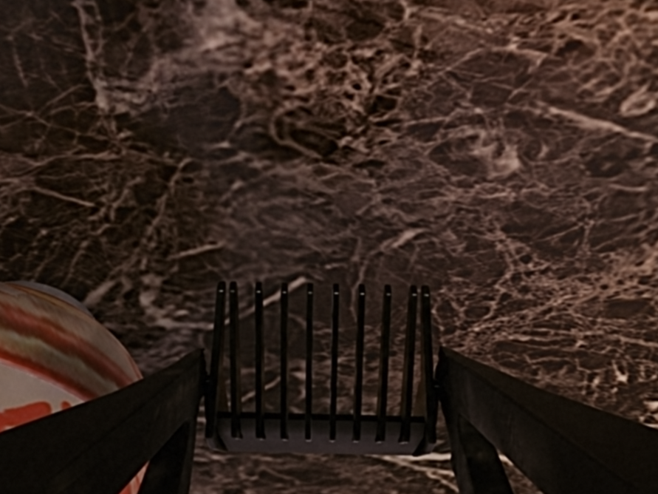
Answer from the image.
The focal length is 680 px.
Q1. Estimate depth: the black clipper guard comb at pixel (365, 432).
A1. Approximately 5.6 inches.

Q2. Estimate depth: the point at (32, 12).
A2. Approximately 6.5 inches.

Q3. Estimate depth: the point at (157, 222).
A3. Approximately 8.0 inches.

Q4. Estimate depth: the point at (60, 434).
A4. Approximately 3.3 inches.

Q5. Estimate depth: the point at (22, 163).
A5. Approximately 7.5 inches.

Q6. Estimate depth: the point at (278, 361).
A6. Approximately 9.4 inches.

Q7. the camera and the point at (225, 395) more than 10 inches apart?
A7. No.

